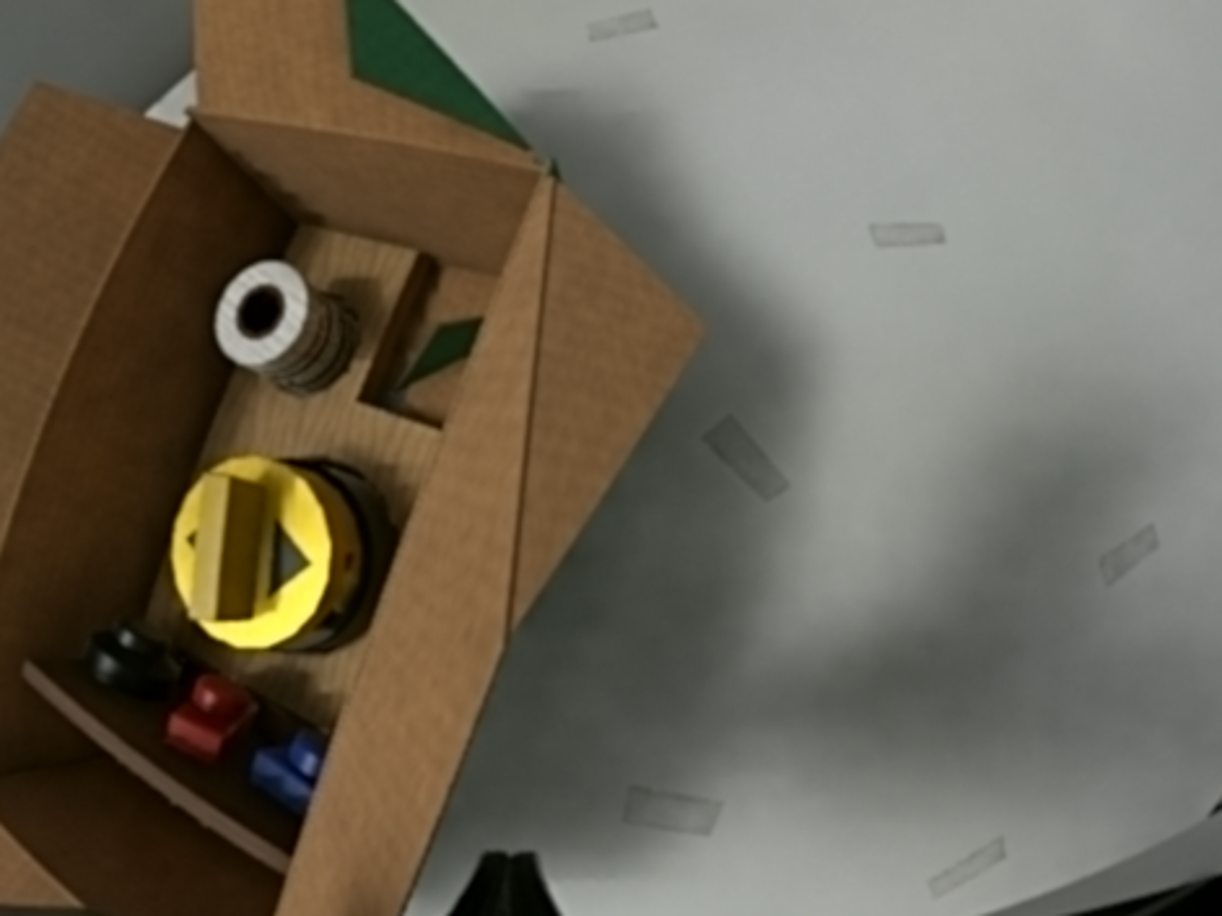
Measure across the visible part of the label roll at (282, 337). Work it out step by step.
True size ≈ 3.1 cm
Endpoints: (264, 373), (311, 285)
Size in pixels = √((311 - 264)² + (373 - 285)²) = 100 px
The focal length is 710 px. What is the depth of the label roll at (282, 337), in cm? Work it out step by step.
Depth = focal length × true size / size in pixels = 710 × 3.1 / 100 = 22.0 cm
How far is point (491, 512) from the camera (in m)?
0.116
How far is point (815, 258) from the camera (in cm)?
23.8
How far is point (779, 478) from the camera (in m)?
0.219
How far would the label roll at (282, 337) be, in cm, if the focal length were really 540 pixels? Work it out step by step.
Depth = focal length × true size / size in pixels = 540 × 3.1 / 100 = 16.7 cm
